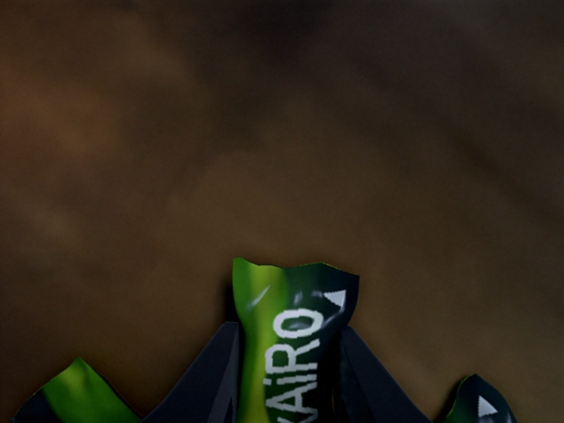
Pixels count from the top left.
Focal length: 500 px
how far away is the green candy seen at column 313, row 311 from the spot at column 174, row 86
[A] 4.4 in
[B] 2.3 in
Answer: B
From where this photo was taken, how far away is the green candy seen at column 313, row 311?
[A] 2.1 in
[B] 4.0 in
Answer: B
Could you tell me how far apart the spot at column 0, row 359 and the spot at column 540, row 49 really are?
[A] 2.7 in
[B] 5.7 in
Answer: B
